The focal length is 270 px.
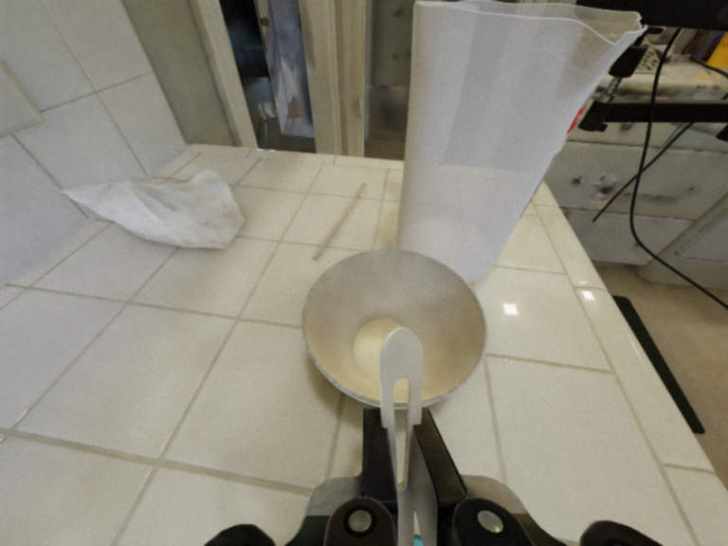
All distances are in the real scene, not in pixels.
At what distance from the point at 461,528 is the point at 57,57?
0.516 m

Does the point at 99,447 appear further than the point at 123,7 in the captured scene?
No

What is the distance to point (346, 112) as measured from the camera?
1626mm

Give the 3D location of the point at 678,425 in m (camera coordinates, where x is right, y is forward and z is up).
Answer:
(0.227, 0.195, -0.110)

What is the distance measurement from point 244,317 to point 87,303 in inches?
6.08

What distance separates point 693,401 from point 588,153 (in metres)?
1.106

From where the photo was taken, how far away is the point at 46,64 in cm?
28.8

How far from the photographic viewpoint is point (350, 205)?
37.2cm

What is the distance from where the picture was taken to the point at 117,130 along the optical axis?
0.367 metres

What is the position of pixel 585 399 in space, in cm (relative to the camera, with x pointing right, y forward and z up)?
(17.1, 20.8, -9.8)

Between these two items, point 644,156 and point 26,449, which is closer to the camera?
point 26,449

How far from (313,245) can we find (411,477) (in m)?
0.271

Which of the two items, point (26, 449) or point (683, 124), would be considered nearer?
point (26, 449)

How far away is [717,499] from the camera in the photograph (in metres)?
0.167

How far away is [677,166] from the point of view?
1108 mm

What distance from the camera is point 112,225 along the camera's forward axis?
0.341 metres

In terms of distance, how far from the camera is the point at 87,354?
0.226 meters
